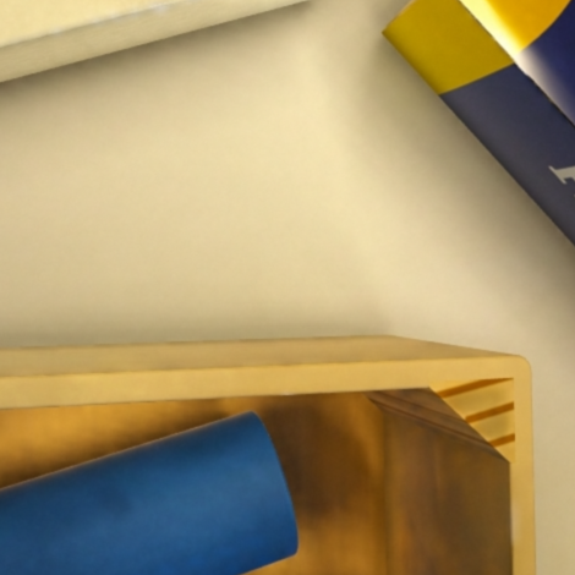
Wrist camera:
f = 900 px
Q1. In terms of distance from the camera, does the blue cylinder located at column 105, row 563 exceed point column 361, row 426? Return a boolean.
A1. False

Q2. Camera distance of point column 453, row 453? (in cm) Round it. Number only.
A2. 17

Q3. What is the depth value of point column 22, row 513? (in cm) Round it. Number only.
A3. 16

